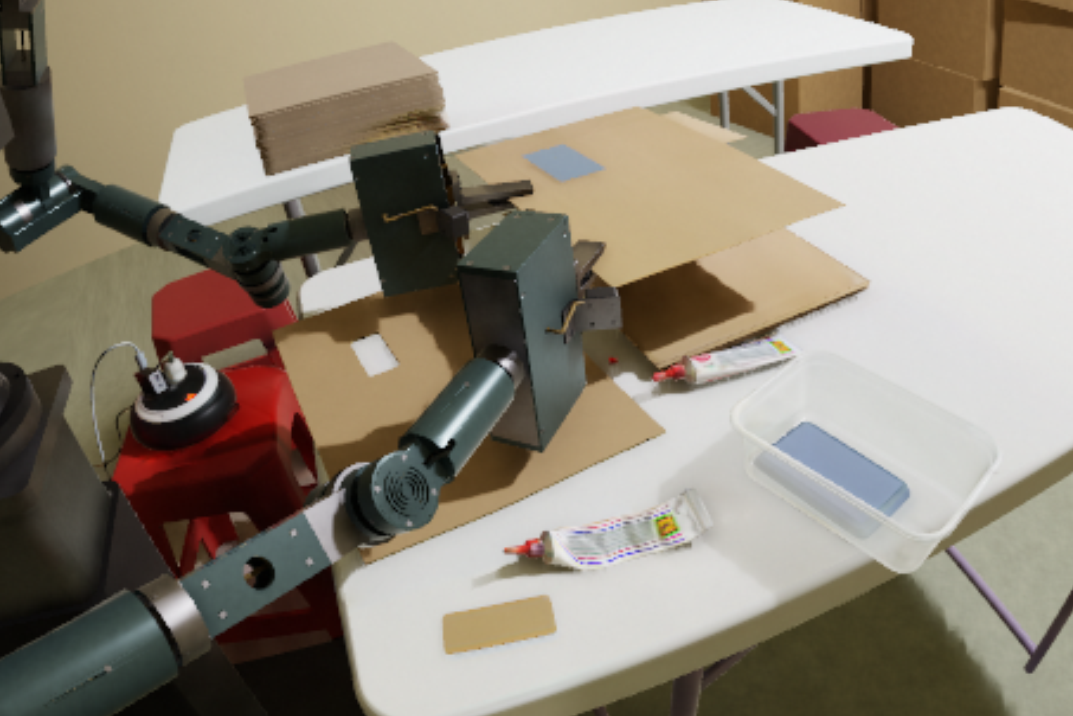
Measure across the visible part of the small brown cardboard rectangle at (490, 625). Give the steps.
True size: about 7.1 cm
Edges: (443, 635), (553, 613)
Size in pixels = sqrt((553 - 443)^2 + (635 - 613)^2) = 112 px
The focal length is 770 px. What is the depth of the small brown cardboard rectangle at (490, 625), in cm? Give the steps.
Depth = focal length * true size / size in pixels = 770 * 7.1 / 112 = 48.8 cm
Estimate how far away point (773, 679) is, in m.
1.116
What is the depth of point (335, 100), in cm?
118.0
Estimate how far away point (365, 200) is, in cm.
72.4
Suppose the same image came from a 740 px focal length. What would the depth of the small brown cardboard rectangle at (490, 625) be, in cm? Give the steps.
Depth = focal length * true size / size in pixels = 740 * 7.1 / 112 = 46.9 cm
